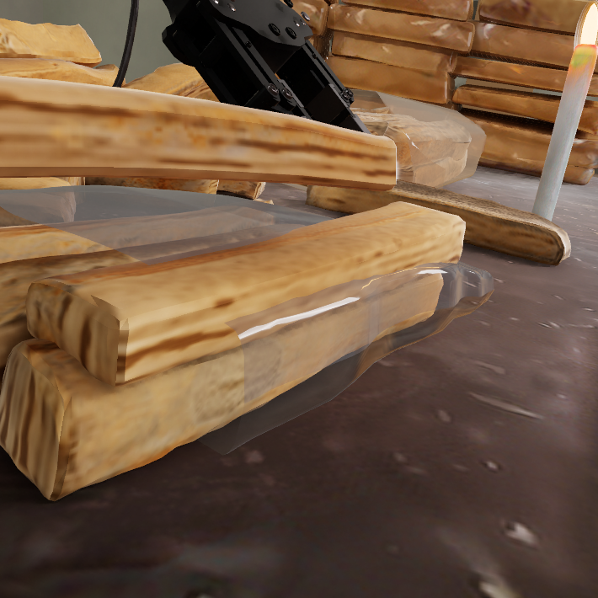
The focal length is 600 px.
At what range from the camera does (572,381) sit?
0.752 feet

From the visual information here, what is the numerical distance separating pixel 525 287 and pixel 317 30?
2.010 ft

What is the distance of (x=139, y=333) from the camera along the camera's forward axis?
12.7 centimetres

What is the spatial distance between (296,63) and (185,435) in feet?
0.653

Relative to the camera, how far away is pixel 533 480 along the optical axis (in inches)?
6.52

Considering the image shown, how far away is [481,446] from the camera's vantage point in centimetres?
17.8

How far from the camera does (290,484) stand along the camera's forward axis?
5.93 inches

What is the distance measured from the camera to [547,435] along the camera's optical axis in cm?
18.9

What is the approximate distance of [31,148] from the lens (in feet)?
0.394

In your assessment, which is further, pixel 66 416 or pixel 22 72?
pixel 22 72

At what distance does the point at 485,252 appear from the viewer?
15.77 inches

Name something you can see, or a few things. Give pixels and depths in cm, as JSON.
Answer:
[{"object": "white burning candle", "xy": [573, 112], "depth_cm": 45.2}, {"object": "clear plastic bag", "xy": [324, 343], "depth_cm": 17.0}]

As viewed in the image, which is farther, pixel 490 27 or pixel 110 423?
pixel 490 27

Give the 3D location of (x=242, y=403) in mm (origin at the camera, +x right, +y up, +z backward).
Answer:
(-16, -29, -171)

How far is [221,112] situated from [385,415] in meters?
0.103

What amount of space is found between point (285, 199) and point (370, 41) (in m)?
0.461

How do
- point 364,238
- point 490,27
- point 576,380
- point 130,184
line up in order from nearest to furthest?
point 364,238 < point 576,380 < point 130,184 < point 490,27

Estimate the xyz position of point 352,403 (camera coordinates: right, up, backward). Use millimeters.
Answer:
(17, -33, -192)
